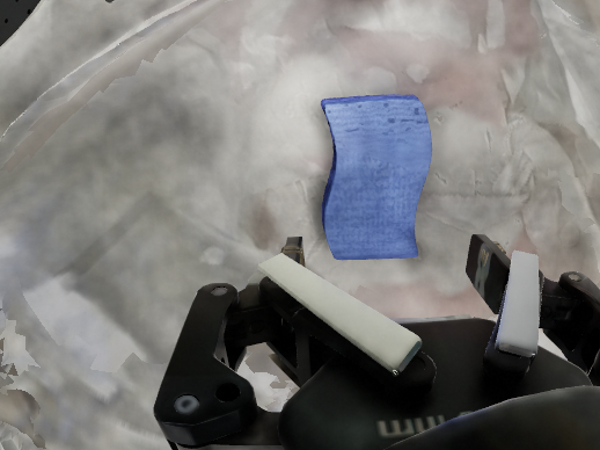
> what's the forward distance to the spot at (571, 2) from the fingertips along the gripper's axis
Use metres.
0.005m
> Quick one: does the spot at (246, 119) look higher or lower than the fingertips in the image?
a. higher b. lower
a
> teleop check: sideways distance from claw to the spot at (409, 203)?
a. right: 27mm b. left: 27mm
a
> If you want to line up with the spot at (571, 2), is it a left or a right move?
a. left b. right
b
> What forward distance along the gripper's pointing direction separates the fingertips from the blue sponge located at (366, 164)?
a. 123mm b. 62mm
b
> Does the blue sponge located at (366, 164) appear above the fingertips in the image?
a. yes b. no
a
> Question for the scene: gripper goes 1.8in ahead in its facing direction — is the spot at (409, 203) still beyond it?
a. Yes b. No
a
